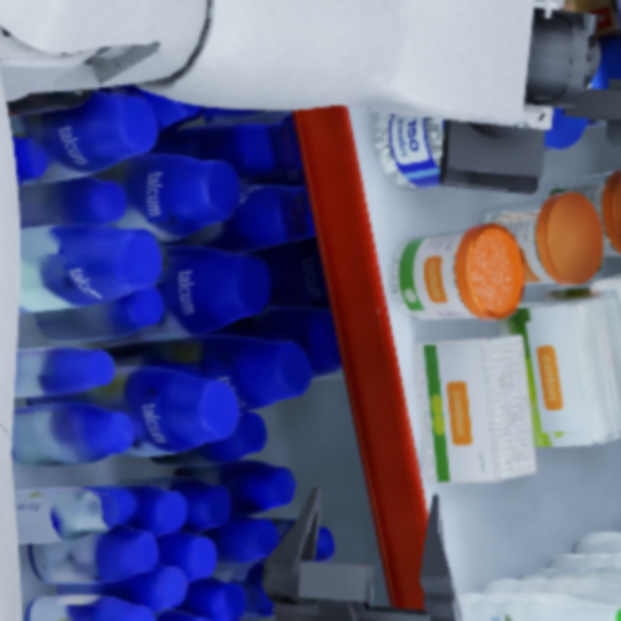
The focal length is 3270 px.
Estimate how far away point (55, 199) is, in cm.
245.1
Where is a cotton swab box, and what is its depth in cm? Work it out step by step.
Location: (498, 408)
Opposite edges: (467, 339), (482, 482)
Span in pixels = √((482 − 467)² + (482 − 339)²) = 144 px
Real span ≈ 10.2 cm
Distance from the camera = focal length × real span ÷ span in pixels = 3270 × 10.2 ÷ 144 = 231.6 cm
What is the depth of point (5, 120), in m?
1.700
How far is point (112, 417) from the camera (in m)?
2.410
